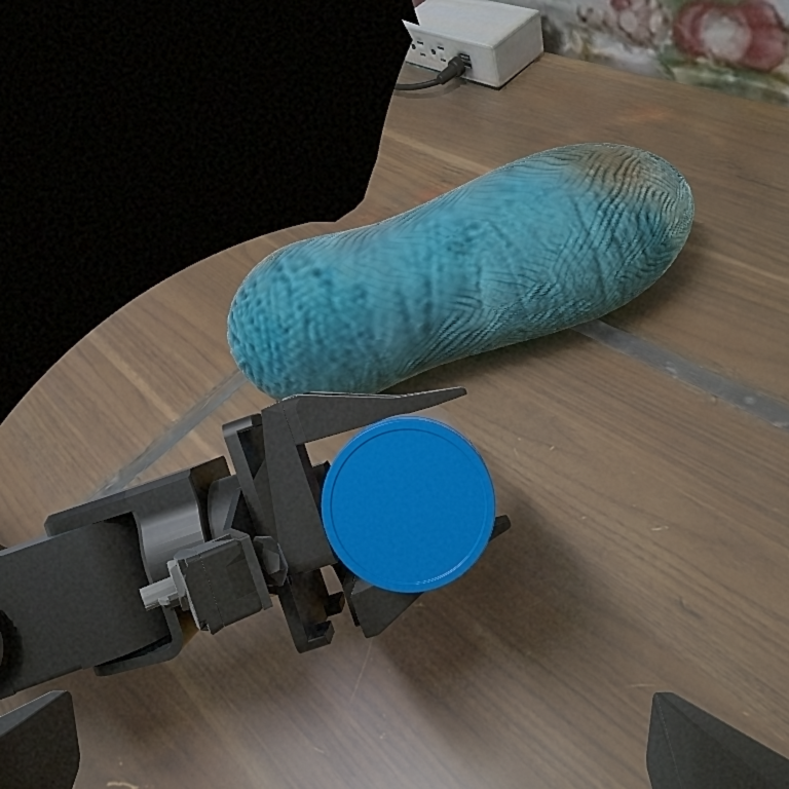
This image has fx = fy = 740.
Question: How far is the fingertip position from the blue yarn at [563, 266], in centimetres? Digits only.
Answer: 38.0

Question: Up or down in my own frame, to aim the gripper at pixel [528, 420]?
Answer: down

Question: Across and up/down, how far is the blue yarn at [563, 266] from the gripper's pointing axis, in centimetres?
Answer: 10.9 right and 3.1 up

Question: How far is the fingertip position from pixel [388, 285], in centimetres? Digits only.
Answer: 37.2

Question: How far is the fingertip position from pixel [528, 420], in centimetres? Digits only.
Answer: 38.8

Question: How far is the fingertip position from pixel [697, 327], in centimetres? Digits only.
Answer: 44.6

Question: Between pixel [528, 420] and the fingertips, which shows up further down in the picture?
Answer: the fingertips

